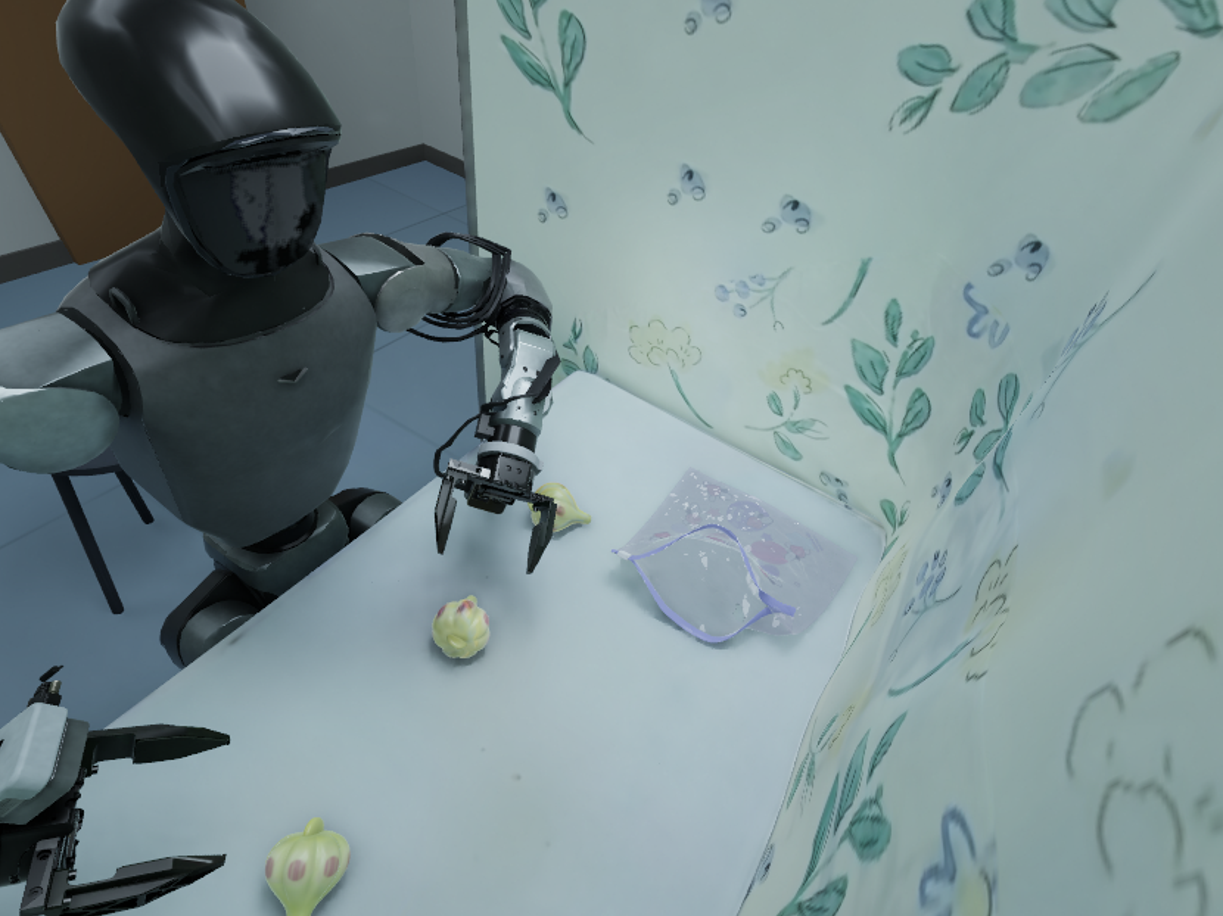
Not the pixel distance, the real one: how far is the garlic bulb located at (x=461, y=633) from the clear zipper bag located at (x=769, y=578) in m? 0.36 meters
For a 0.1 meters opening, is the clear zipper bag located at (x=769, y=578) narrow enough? no
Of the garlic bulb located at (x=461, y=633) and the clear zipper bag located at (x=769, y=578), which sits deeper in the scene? the clear zipper bag
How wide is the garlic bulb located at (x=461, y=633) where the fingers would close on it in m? 0.06 meters
